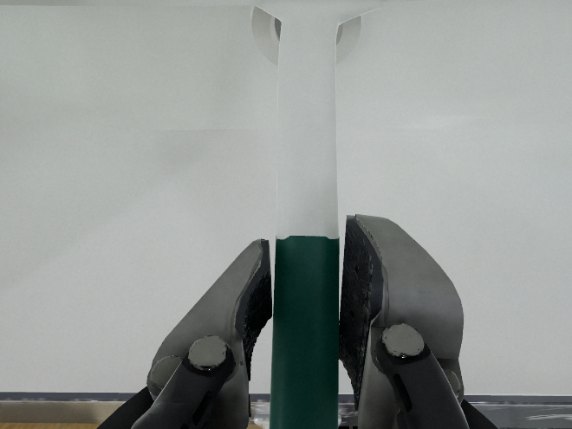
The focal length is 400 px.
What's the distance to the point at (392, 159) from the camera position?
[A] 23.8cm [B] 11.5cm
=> [A] 23.8cm
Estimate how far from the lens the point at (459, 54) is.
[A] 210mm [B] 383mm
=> [A] 210mm
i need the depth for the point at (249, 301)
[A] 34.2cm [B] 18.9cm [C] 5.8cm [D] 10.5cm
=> [D] 10.5cm
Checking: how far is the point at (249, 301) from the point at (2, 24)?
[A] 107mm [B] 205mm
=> [B] 205mm
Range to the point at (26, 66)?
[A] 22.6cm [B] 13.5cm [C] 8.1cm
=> [A] 22.6cm
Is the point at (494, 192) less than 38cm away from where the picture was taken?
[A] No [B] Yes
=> [B] Yes
